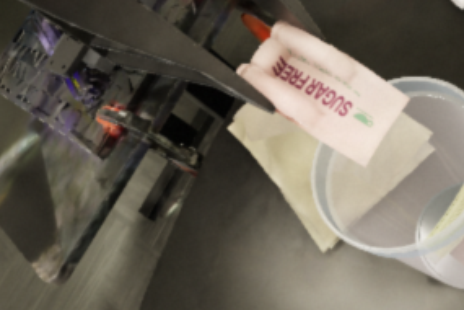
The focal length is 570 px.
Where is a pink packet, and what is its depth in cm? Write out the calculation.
Position in the image: (302, 66)
Opposite edges: (258, 49), (386, 132)
Size in pixels = √((386 - 258)² + (132 - 49)²) = 153 px
Actual size ≈ 6.3 cm
Depth = focal length × actual size / size in pixels = 570 × 6.3 / 153 = 23.5 cm
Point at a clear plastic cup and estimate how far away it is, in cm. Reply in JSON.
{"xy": [401, 186], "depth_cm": 35.4}
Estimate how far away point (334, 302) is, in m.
0.380
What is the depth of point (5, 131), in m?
0.883
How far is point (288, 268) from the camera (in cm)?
41.4
